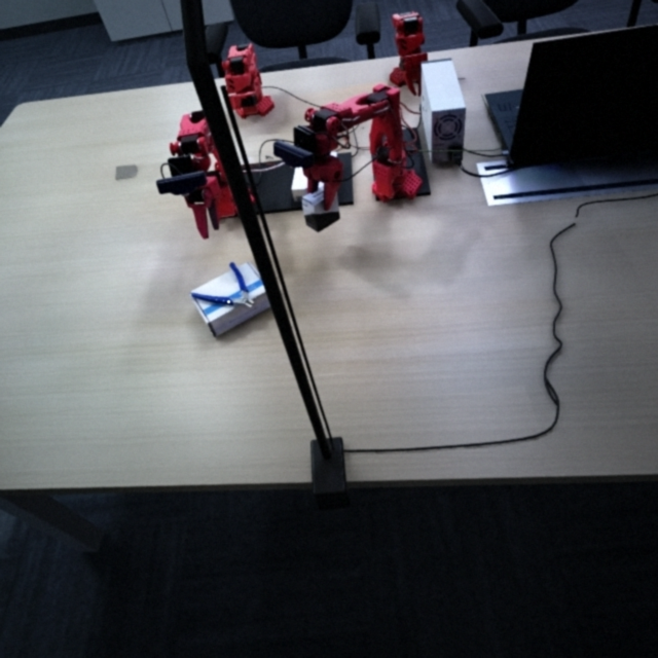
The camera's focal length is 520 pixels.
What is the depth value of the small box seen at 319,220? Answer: about 98 cm
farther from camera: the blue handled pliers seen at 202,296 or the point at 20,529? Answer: the point at 20,529
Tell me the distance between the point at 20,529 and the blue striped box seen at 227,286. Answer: about 119 cm
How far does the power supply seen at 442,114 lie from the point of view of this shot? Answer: about 109 cm
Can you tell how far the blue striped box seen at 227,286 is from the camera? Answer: about 98 cm
